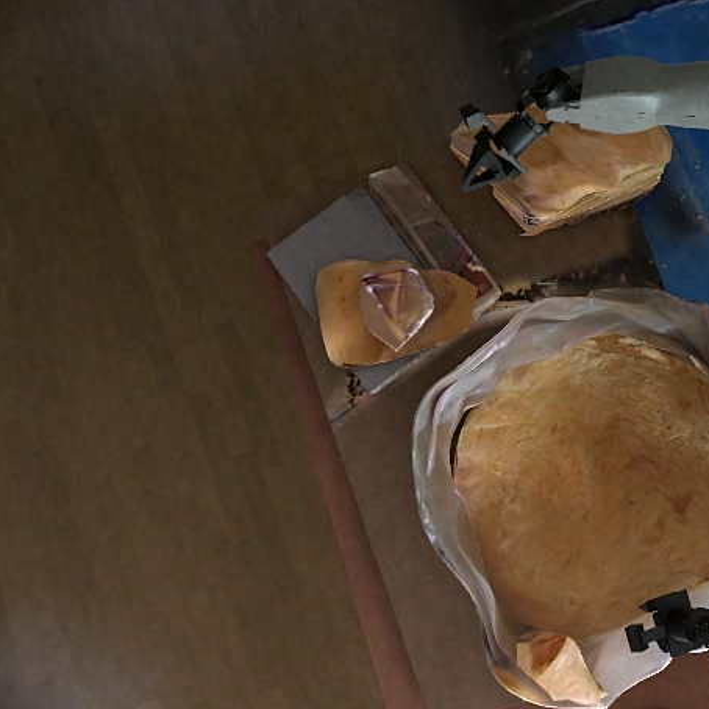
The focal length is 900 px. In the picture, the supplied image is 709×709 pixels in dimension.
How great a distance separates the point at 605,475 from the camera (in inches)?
66.83

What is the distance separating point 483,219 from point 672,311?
16.18 inches

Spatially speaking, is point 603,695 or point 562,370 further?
point 562,370

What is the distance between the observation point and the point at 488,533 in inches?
67.15

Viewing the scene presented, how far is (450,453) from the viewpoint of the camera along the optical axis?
5.798ft

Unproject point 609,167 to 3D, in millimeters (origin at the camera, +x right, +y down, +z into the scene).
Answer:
(469, -342, 1643)

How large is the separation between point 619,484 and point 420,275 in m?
0.549

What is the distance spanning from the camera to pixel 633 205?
1790 millimetres

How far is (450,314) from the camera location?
1649 mm

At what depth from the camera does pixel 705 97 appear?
4.550 ft

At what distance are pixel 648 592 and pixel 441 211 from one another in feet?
2.742

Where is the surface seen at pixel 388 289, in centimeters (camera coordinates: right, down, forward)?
(6.3, -12.1, 167.1)

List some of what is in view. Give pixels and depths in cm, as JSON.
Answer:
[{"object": "long narrow box", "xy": [441, 242], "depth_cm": 176.1}, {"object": "small wrapped food", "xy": [399, 294], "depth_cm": 166.7}, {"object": "scale pan", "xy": [359, 224], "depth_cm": 173.7}]

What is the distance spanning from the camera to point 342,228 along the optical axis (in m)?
1.739

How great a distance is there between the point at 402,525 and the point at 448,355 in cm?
35.0

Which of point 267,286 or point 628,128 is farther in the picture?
point 267,286

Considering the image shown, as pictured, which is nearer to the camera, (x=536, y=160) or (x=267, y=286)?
(x=536, y=160)

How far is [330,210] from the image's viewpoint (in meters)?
1.745
